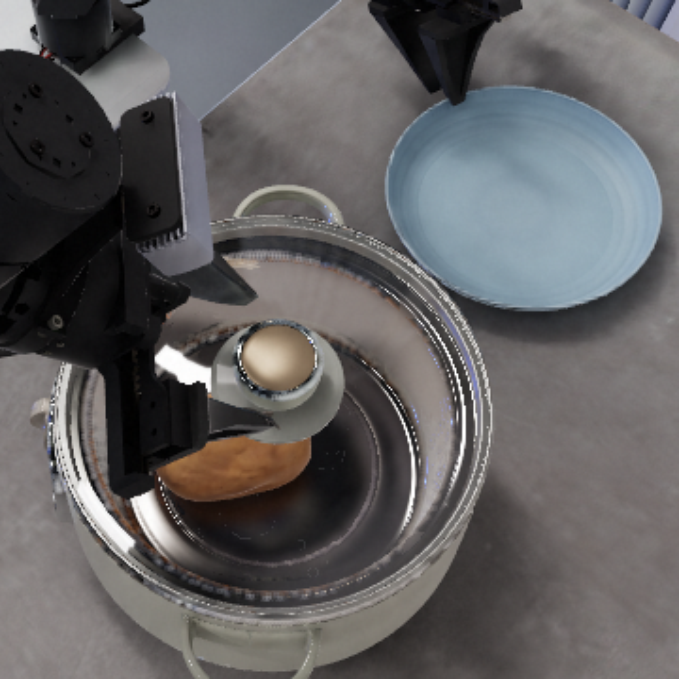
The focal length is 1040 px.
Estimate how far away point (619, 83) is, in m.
0.83
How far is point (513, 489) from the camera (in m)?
0.68
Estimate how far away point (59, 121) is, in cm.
34.6
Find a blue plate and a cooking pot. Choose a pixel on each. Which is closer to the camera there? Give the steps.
Blue plate: at (538, 232), depth ≈ 76.0 cm
Cooking pot: at (193, 630), depth ≈ 53.6 cm
Comparison: 53.6 < 76.0
Answer: cooking pot
